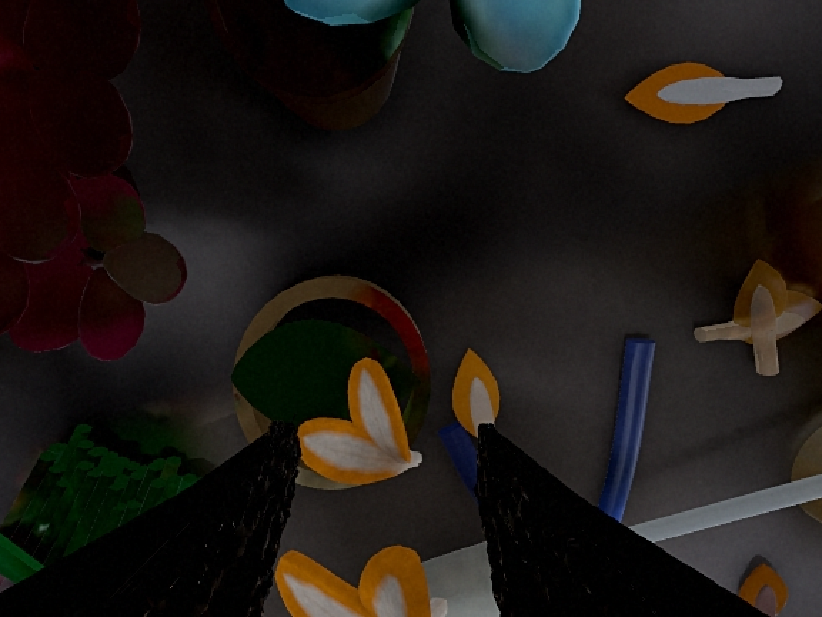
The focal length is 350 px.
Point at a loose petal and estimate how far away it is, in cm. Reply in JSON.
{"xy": [678, 83], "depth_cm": 12.8}
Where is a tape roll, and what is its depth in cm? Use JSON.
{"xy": [324, 283], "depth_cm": 13.4}
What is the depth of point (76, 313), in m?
0.079
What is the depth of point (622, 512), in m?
0.164
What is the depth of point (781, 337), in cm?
15.2
